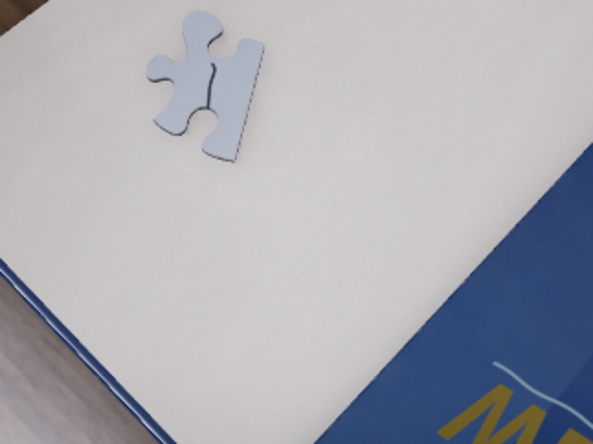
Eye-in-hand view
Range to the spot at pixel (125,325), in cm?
23.9 cm.
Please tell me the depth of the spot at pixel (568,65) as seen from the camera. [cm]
27.9 cm.
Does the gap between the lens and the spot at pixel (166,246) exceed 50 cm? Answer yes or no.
No.
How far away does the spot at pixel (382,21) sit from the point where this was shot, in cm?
28.1 cm.
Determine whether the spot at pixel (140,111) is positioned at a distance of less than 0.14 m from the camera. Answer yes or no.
No.
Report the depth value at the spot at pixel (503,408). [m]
0.219 m.
